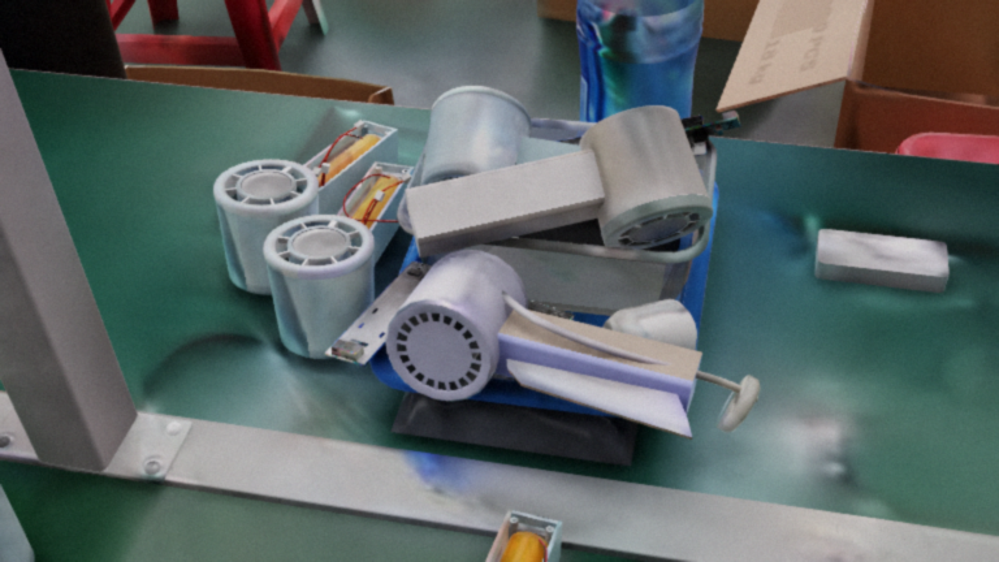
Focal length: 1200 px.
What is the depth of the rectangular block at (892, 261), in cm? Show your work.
Real size: about 7.3 cm
Edge pixels: (815, 253), (947, 268)
Size in pixels = sqrt((947 - 815)^2 + (268 - 253)^2) = 133 px
Distance from the camera = focal length * real size / size in pixels = 1200 * 7.3 / 133 = 65.9 cm
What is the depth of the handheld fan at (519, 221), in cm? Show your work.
Real size: about 14.7 cm
Edge pixels: (421, 257), (694, 159)
Size in pixels = sqrt((694 - 421)^2 + (257 - 159)^2) = 290 px
Distance from the camera = focal length * real size / size in pixels = 1200 * 14.7 / 290 = 60.8 cm
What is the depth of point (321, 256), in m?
0.622
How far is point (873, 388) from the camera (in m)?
0.628
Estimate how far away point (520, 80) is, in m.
2.222
